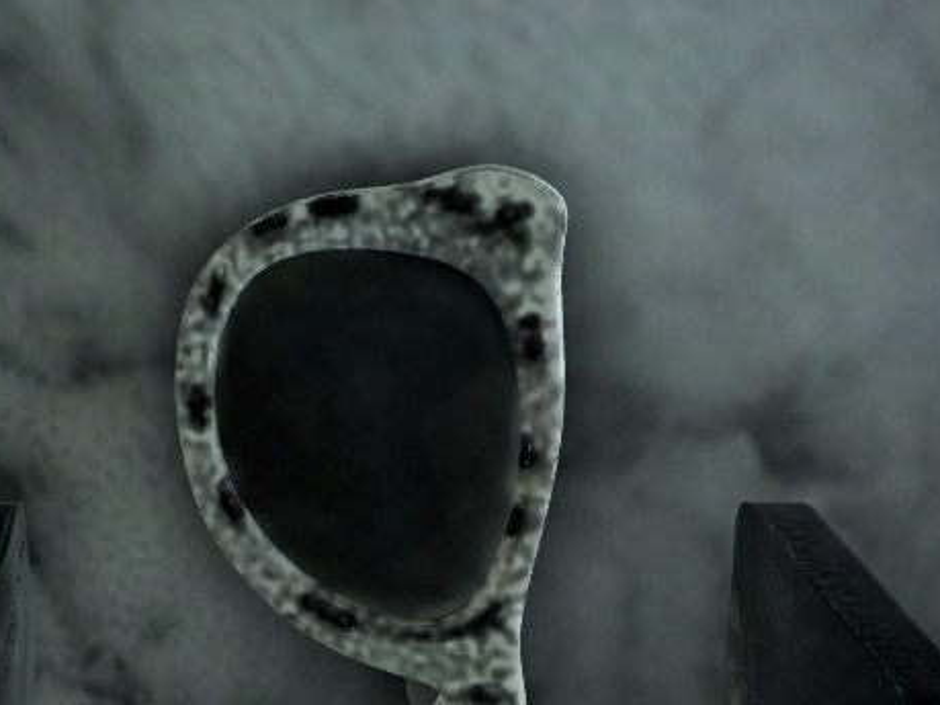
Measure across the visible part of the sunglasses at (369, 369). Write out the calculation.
Physical span ≈ 5.3 cm
Edges: (366, 663), (372, 189)
Span in pixels = √((372 − 366)² + (663 − 189)²) = 474 px
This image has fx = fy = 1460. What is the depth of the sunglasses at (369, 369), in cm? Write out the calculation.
Distance = focal length × physical span ÷ span in pixels = 1460 × 5.3 ÷ 474 = 16.3 cm
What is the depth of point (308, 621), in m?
0.165
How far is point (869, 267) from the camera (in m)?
0.174
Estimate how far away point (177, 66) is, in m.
0.169
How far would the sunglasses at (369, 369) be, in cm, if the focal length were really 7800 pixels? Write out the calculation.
Distance = focal length × physical span ÷ span in pixels = 7800 × 5.3 ÷ 474 = 87.2 cm
